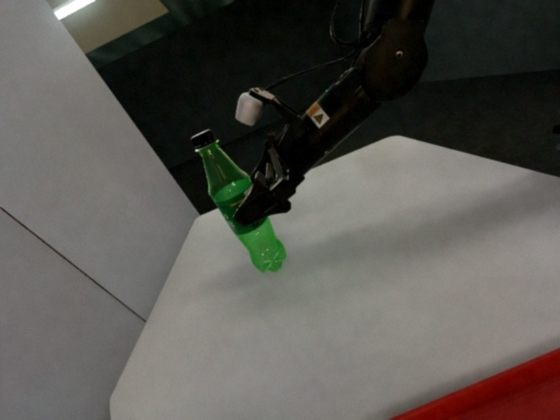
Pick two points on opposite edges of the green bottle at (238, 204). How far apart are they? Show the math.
True size ~ 21.5 cm
Endpoints: (209, 145), (272, 271)
Apparent size = sqrt((272 - 209)**2 + (271 - 145)**2) = 141 px
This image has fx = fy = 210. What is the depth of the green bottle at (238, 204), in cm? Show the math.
Distance from the camera = focal length * true size / apparent size = 210 * 21.5 / 141 = 32.0 cm
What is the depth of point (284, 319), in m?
0.283
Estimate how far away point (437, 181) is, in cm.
39.7
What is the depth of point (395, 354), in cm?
20.7
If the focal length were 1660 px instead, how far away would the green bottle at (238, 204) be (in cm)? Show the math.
Distance from the camera = focal length * true size / apparent size = 1660 * 21.5 / 141 = 253.1 cm
